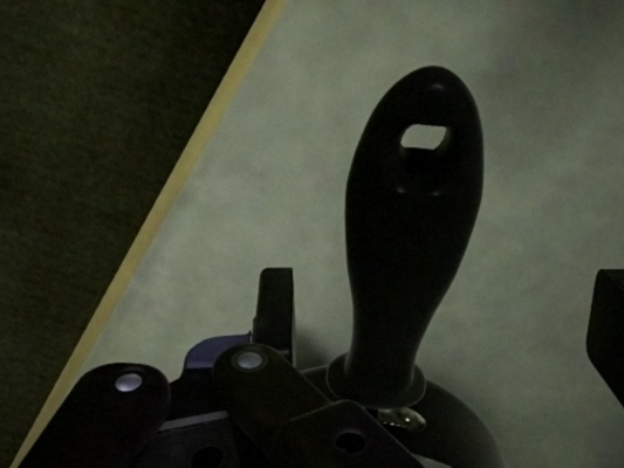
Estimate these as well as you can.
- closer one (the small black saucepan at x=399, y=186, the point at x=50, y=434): the point at x=50, y=434
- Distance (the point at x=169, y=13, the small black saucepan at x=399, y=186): 0.594 metres
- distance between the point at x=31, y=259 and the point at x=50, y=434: 0.808 metres
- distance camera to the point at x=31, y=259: 0.850 metres
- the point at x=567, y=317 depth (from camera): 0.326 metres
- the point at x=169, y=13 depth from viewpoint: 0.719 metres
